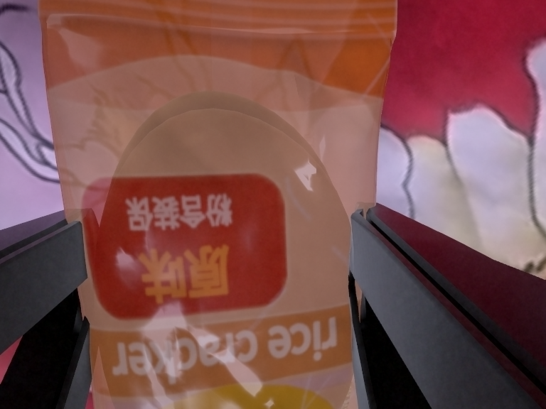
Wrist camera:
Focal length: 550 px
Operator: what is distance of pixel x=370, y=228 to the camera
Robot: About 7 cm
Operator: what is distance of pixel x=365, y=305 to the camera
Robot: About 8 cm
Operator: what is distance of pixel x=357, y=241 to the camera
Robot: About 7 cm
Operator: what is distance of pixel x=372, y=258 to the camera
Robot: About 6 cm
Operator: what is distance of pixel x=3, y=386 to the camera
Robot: About 7 cm
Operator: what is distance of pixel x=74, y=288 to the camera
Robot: About 7 cm
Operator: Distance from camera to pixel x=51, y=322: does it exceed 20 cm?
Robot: Nope
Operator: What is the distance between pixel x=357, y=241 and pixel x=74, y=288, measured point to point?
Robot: About 4 cm
